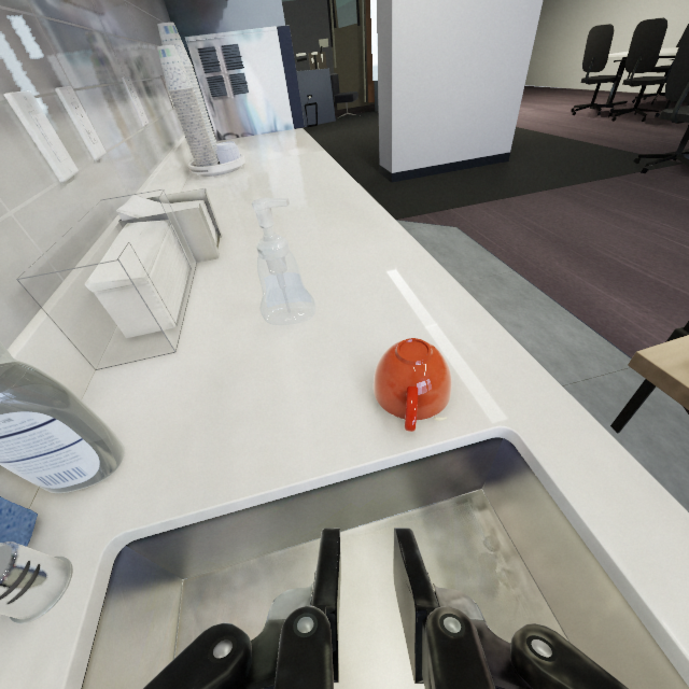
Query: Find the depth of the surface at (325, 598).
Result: 8.9 cm
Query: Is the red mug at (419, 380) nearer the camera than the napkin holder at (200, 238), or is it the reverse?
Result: The red mug
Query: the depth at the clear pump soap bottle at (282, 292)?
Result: 47.5 cm
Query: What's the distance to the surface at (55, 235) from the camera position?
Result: 48.2 cm
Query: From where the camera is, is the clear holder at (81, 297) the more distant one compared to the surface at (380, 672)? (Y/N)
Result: Y
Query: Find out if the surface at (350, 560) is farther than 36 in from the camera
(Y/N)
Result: N
